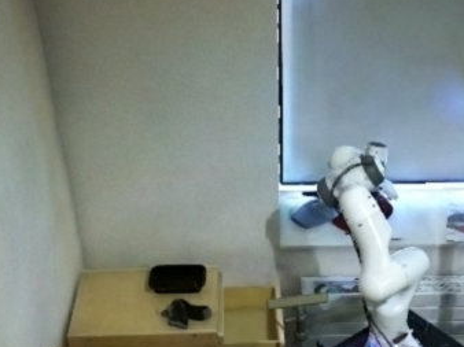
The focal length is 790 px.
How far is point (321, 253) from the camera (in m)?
3.238
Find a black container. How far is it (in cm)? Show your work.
Position in the image: (181, 284)
Edge pixels: (148, 279), (205, 279)
Size in pixels = 205 − 148 = 57 px
True size ≈ 22.7 cm
Depth = focal length × true size ÷ size in pixels = 790 × 22.7 ÷ 57 = 314.6 cm
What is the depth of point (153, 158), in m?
3.024
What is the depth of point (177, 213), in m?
3.170
